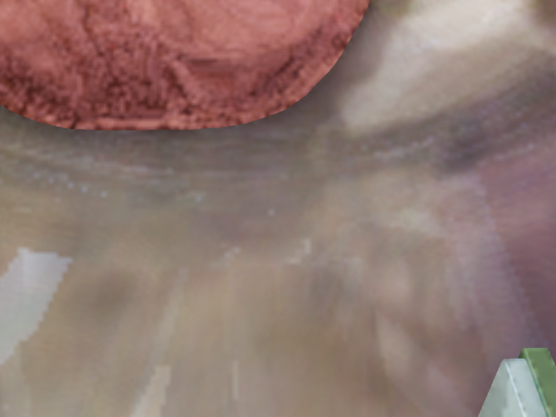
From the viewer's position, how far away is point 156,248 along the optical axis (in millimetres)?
303

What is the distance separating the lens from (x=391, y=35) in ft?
0.96

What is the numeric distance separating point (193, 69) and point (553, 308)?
0.15 m

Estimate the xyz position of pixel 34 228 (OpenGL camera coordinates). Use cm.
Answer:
(-10.4, -0.8, -29.5)

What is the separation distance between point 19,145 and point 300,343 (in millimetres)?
154

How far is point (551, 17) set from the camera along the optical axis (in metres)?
0.29

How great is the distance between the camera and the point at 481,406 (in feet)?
0.78

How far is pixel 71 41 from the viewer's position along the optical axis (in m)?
0.25

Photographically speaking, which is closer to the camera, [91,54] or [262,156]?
[91,54]

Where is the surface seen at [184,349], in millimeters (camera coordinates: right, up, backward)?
(-35, -53, -266)

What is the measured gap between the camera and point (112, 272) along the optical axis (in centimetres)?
28.9

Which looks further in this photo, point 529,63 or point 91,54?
point 529,63

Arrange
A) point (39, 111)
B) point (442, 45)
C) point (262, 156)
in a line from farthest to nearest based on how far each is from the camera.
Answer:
point (262, 156)
point (442, 45)
point (39, 111)

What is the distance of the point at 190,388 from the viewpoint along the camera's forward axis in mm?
253

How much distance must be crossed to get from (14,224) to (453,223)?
0.603 feet

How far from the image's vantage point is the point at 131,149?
32.1 cm

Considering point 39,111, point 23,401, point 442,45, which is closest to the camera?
point 23,401

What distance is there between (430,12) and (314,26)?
0.200 ft

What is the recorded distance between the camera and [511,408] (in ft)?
0.33

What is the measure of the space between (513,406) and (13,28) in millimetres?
213

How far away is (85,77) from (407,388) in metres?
0.16

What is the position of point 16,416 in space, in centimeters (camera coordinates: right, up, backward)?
(-8.8, -7.0, -23.2)

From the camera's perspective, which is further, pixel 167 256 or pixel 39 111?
pixel 167 256
